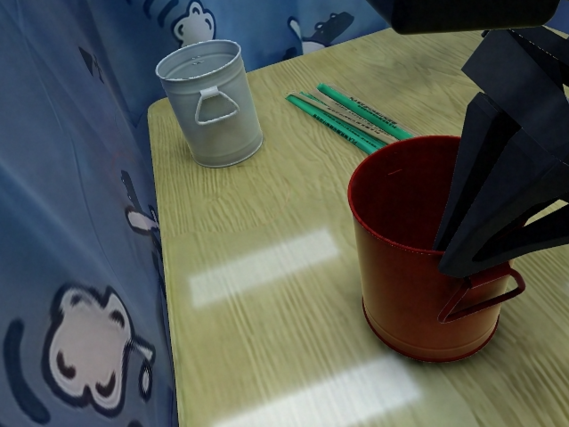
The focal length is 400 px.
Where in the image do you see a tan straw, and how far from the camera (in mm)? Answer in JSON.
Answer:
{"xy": [345, 94], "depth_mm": 544}

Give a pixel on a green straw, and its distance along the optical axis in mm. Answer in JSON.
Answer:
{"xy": [328, 120], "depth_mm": 505}

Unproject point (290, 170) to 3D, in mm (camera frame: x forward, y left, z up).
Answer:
(456, -7, 49)

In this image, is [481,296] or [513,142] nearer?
[513,142]

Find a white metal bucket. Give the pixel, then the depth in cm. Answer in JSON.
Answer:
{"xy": [213, 107], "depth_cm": 43.0}

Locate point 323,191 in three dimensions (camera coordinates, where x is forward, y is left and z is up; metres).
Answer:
(0.421, -0.041, 0.023)

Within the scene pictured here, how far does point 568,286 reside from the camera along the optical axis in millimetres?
295

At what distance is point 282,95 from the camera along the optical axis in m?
0.585

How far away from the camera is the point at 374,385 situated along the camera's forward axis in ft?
0.890

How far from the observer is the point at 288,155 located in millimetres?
477

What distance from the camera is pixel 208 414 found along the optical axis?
0.278 metres

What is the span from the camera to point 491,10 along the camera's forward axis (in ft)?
0.312

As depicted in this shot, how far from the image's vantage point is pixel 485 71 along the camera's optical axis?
0.524 feet

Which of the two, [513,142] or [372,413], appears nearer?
[513,142]

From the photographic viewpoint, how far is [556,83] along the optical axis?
133mm

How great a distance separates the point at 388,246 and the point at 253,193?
0.253 meters

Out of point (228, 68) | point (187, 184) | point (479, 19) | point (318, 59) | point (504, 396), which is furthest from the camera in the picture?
point (318, 59)

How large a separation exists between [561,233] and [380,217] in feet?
0.447

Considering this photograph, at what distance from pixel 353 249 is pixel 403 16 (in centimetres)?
27.7

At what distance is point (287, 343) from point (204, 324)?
0.073 metres
